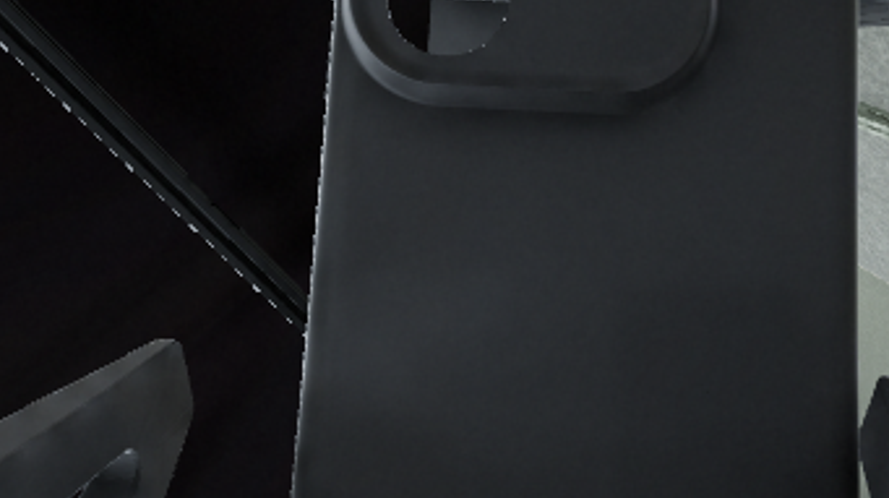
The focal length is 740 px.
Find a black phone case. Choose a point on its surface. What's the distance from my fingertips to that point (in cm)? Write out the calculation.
Where the fingertips would meet: at (529, 390), depth ≈ 10.8 cm
Black phone case: at (514, 426), depth ≈ 9.8 cm
Ahead = object depth - fingertip depth = 9.8 - 10.8 = -1.0 cm
Right of the fingertips ≈ -0.2 cm
Down from the fingertips ≈ 0.2 cm
Total distance = √(ahead² + right² + down²) = √((-1.0)² + (-0.2)² + 0.2²) = 1.0 cm
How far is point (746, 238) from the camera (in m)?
0.102
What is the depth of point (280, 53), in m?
1.176
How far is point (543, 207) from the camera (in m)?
0.102
